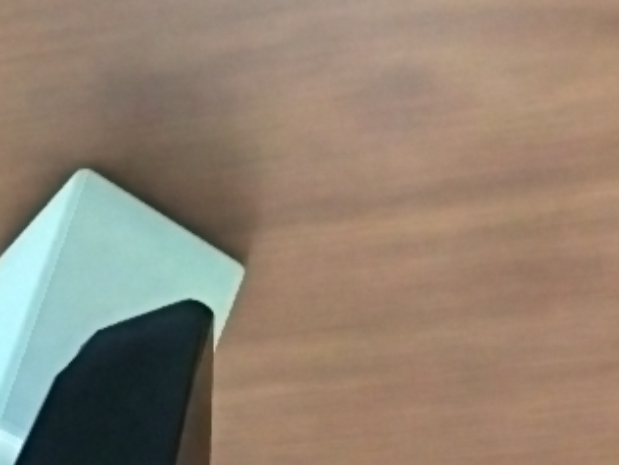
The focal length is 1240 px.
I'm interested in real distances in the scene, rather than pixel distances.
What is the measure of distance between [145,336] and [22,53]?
114 mm

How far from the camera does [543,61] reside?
0.650 feet

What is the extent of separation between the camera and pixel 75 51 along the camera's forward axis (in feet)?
0.69

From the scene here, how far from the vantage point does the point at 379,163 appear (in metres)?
0.22

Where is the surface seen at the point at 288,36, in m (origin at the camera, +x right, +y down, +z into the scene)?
(-0.003, -0.032, 0.201)

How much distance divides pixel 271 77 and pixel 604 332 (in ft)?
0.27

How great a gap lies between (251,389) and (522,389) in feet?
0.18

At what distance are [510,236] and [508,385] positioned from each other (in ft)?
0.13

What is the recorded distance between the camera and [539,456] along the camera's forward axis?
26.3 centimetres

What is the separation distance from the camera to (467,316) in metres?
0.24

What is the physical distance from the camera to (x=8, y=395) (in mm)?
191

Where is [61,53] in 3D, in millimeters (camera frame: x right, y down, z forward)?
(-42, -30, 210)

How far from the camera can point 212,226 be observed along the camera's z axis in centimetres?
23.2

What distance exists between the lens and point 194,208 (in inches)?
9.02

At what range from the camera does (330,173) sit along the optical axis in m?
0.22

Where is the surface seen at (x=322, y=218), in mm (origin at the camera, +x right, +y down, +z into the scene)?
(2, -3, 227)
